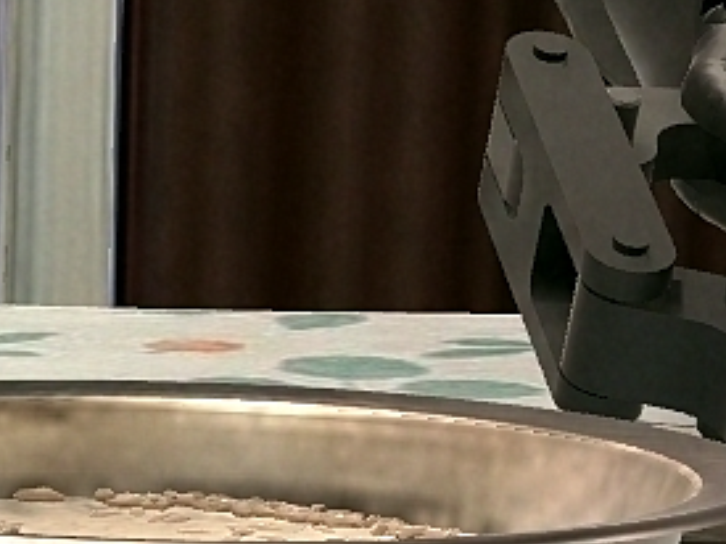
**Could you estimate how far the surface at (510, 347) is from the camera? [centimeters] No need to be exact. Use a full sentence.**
Looking through the camera, the surface at (510, 347) is about 102 centimeters away.

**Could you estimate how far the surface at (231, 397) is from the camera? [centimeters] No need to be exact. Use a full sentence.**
Looking through the camera, the surface at (231, 397) is about 58 centimeters away.

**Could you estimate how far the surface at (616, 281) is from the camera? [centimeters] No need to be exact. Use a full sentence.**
Looking through the camera, the surface at (616, 281) is about 61 centimeters away.

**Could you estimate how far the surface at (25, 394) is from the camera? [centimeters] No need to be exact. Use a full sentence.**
Looking through the camera, the surface at (25, 394) is about 58 centimeters away.

